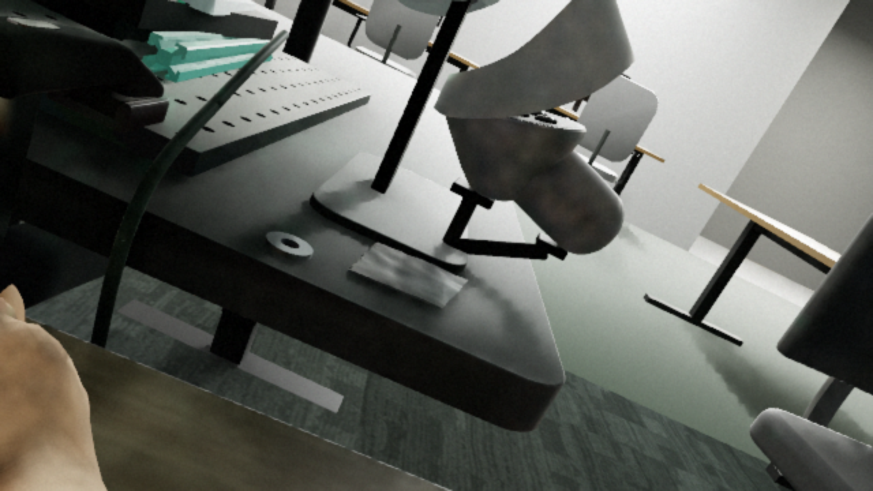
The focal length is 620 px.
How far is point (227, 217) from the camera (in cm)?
23.6
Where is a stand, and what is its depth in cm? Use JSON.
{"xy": [442, 240], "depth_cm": 31.5}
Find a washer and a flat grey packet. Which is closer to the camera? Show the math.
Washer: at (299, 254), depth ≈ 22.8 cm
Flat grey packet: at (424, 273), depth ≈ 26.8 cm
Comparison: 22.8 < 26.8
Answer: washer
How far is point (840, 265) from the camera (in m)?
1.160
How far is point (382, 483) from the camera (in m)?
0.180
